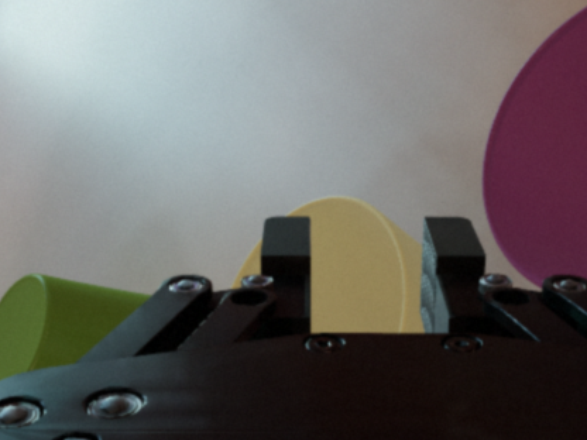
the spot at pixel column 194, row 409 further than 0.056 m from cam Answer: Yes
depth of the spot at pixel column 257, row 349
Measure in m. Just the number. Answer: 0.113
What's the camera depth reading for the spot at pixel column 249, row 425? Measure in m. Just the number. Answer: 0.097
Estimate the distance between the camera and the spot at pixel column 140, row 382. Measure in m. Just the number. Answer: 0.106
Are the camera and the spot at pixel column 408, row 416 separated by more than 0.04 m? Answer: Yes
How far from the camera would you say the spot at pixel column 92, row 358 is? Measure in m. Just the number. Answer: 0.118
Along the viewing direction, how far away is the spot at pixel column 518, row 435? Measure in m. Just the number. Answer: 0.095
Based on this photo, what's the distance between the spot at pixel column 249, row 425 and the spot at pixel column 140, row 382? Measure in m. Just the number. Answer: 0.015
